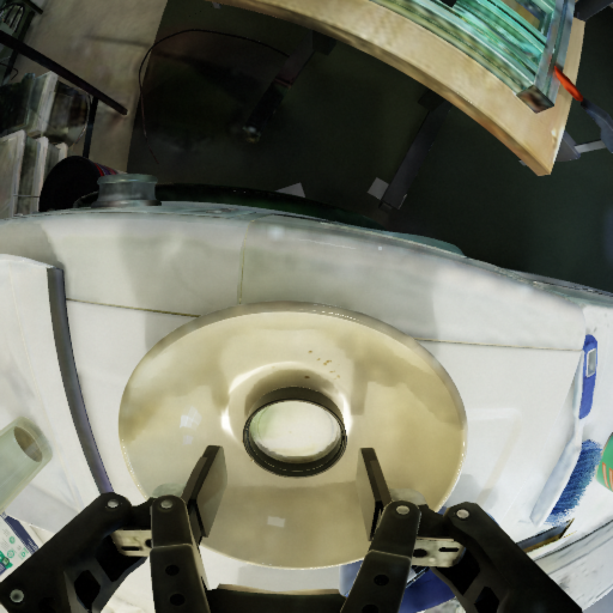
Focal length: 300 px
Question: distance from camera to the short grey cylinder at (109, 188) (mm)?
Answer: 177 mm.

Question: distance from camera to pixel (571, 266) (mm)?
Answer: 1142 mm.

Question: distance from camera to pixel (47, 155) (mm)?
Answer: 646 mm.

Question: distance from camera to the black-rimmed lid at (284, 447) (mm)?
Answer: 146 mm.

